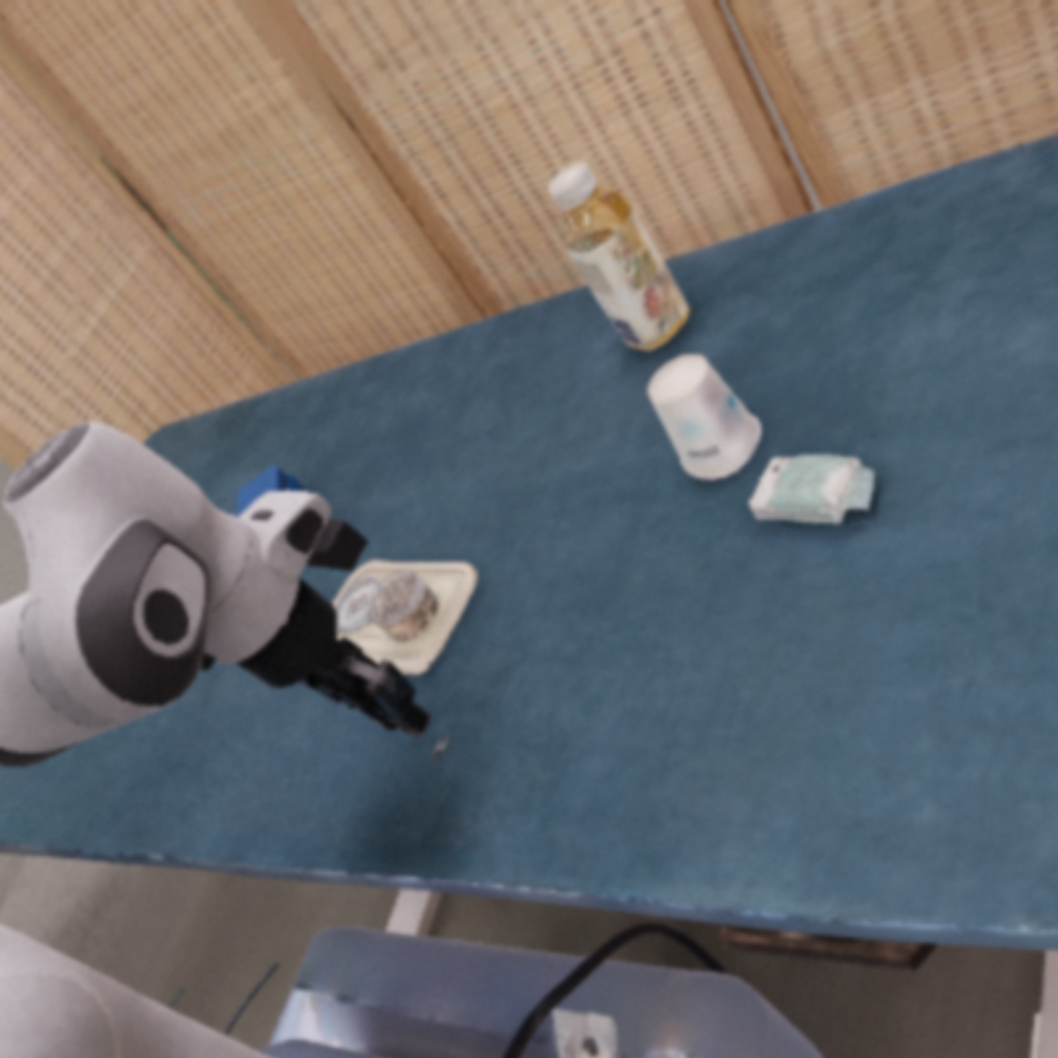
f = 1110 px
* **camera-to-round container distance:** 1.002 metres
* **true length of the drink bottle at pixel <602, 242>:** 0.156 metres
* **the drink bottle at pixel <602, 242> real width:** 0.069 metres
* **the drink bottle at pixel <602, 242> depth from viewpoint:** 0.989 metres
